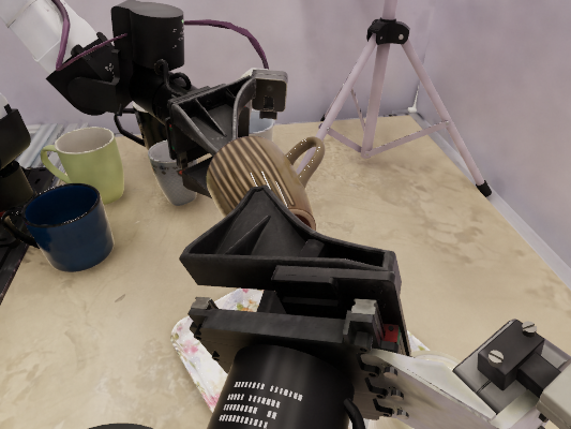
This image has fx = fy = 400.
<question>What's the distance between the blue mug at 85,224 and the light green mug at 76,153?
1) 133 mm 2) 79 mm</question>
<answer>1</answer>
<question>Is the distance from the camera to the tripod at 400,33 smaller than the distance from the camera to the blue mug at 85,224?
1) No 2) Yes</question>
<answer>1</answer>
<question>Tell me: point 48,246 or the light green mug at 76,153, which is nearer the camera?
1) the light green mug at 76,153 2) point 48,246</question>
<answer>2</answer>
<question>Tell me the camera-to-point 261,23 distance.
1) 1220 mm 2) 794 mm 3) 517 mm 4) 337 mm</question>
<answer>2</answer>
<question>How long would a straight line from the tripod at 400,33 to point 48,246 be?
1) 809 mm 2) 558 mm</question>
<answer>2</answer>
